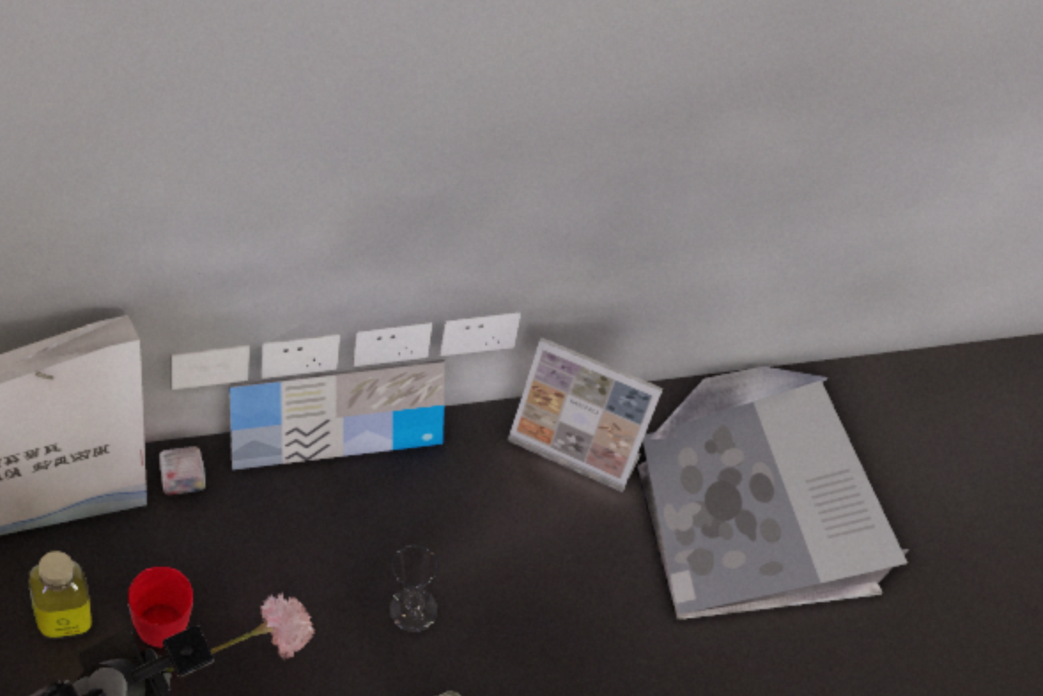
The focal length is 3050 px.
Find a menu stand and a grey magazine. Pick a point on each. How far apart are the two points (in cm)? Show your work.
Menu stand: pixel (604, 415), depth ≈ 349.2 cm
Grey magazine: pixel (804, 518), depth ≈ 358.7 cm
Gap in the image plane ≈ 26.4 cm
Depth gap = 358.7 - 349.2 = 9.5 cm
Distance = √(gap in the image plane² + depth gap²) = √(26.4² + 9.5²) = 28.1 cm
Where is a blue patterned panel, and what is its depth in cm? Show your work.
Location: (317, 418)
Edge pixels: (230, 427), (444, 401)
Size in pixels = √((444 - 230)² + (427 - 401)²) = 216 px
True size ≈ 24.9 cm
Distance from the camera = focal length × true size / size in pixels = 3050 × 24.9 / 216 = 351.6 cm
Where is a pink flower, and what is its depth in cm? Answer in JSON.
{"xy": [291, 640], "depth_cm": 331.0}
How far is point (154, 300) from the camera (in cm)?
322.5
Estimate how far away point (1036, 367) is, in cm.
373.4
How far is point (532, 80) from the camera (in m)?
2.96
